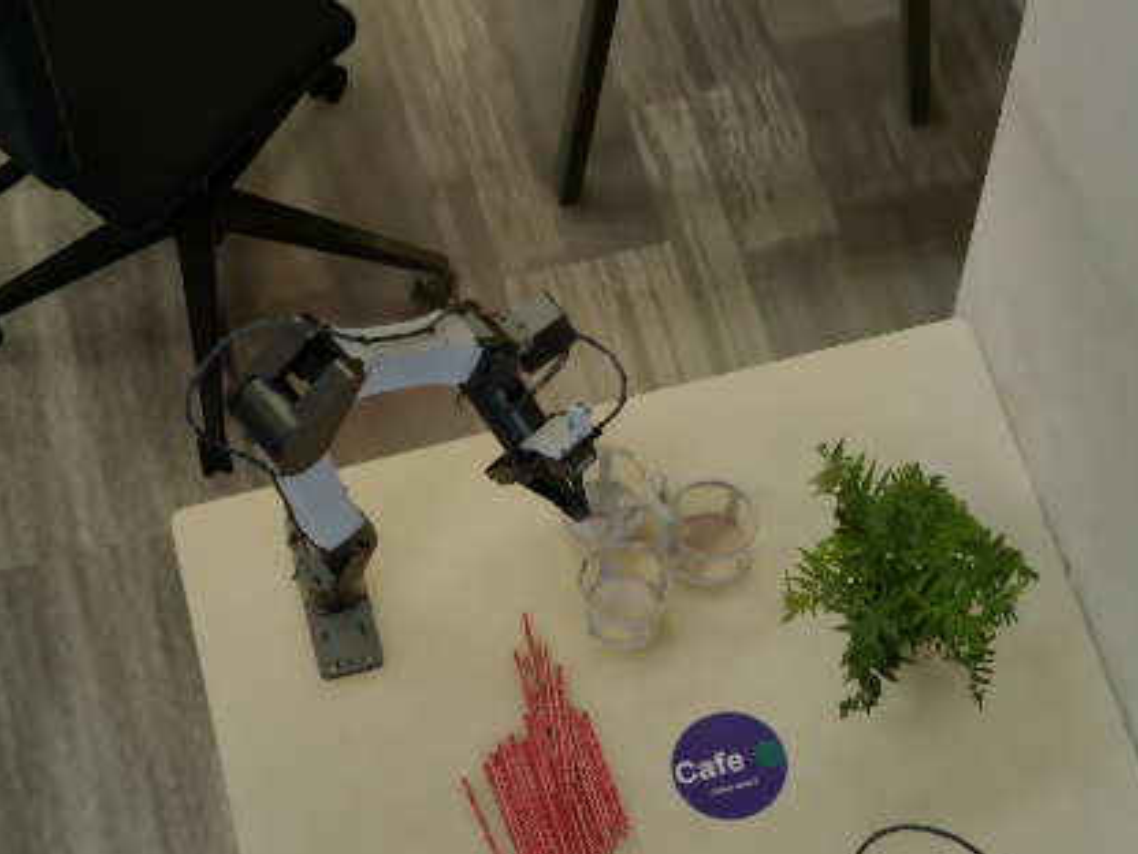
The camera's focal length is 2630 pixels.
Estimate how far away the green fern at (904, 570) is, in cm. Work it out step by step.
True size ~ 24.8 cm
Endpoints: (852, 708), (941, 476)
Size in pixels = sqrt((941 - 852)**2 + (708 - 476)**2) = 248 px
Depth = focal length * true size / size in pixels = 2630 * 24.8 / 248 = 263.0 cm
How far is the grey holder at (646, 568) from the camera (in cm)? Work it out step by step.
True size ~ 17.6 cm
Endpoints: (621, 648), (672, 487)
Size in pixels = sqrt((672 - 621)**2 + (648 - 487)**2) = 169 px
Depth = focal length * true size / size in pixels = 2630 * 17.6 / 169 = 273.9 cm
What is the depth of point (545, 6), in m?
4.044
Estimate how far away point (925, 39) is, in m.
3.736
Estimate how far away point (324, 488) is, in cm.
258.5
